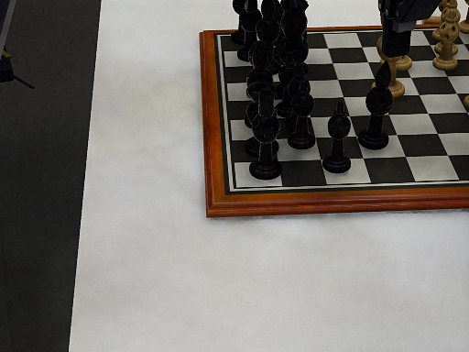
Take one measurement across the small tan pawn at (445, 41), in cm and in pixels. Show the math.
True size ≈ 5.9 cm
Opposite edges: (444, 70), (447, 16)
Size in pixels = √((447 - 444)² + (70 - 16)²) = 54 px
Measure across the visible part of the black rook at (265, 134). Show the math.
True size ≈ 8.3 cm
Opposite edges: (265, 89), (265, 180)
Size in pixels = 180 - 89 = 91 px
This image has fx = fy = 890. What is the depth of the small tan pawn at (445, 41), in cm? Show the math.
Depth = focal length × true size / size in pixels = 890 × 5.9 / 54 = 97.2 cm
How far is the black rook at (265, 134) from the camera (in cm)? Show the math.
Depth = focal length × true size / size in pixels = 890 × 8.3 / 91 = 81.2 cm
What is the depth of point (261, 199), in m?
0.769
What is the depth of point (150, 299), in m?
0.681
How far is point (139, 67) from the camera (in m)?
1.013
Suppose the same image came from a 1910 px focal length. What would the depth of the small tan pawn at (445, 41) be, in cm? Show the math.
Depth = focal length × true size / size in pixels = 1910 × 5.9 / 54 = 208.7 cm
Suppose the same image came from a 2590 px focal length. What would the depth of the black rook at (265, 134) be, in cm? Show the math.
Depth = focal length × true size / size in pixels = 2590 × 8.3 / 91 = 236.2 cm
